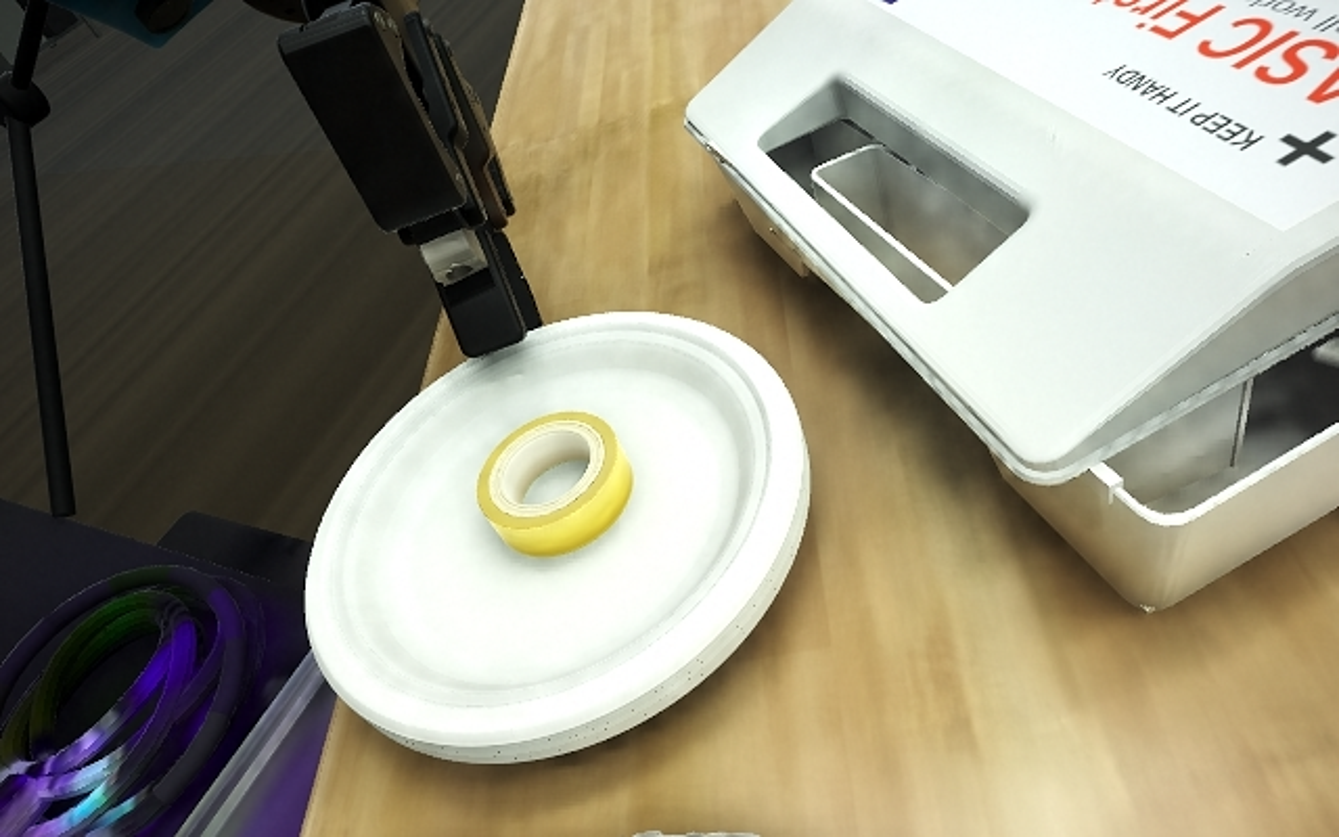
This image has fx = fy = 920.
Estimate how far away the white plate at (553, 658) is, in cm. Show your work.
Real size ≈ 14.7 cm
Edge pixels: (332, 690), (786, 387)
Size in the image = √((786 - 332)² + (690 - 387)²) = 546 px
Depth = focal length · real size / size in the image = 920 · 14.7 / 546 = 24.8 cm
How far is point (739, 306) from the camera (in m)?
0.34
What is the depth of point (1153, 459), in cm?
22.0
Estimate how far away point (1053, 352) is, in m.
0.20
